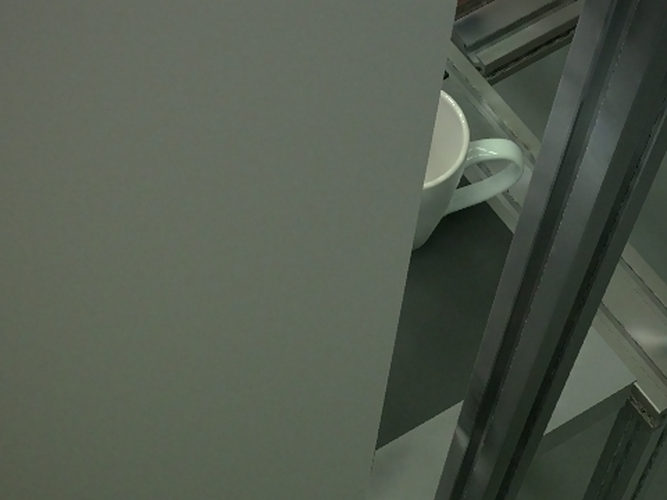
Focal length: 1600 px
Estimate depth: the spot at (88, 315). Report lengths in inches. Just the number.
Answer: 18.7
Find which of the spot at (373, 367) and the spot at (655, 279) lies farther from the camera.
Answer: spot at (655, 279)
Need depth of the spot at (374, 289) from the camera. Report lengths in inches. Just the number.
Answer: 22.8
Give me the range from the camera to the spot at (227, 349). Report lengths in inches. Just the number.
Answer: 21.7
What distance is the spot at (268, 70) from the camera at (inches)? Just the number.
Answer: 16.5
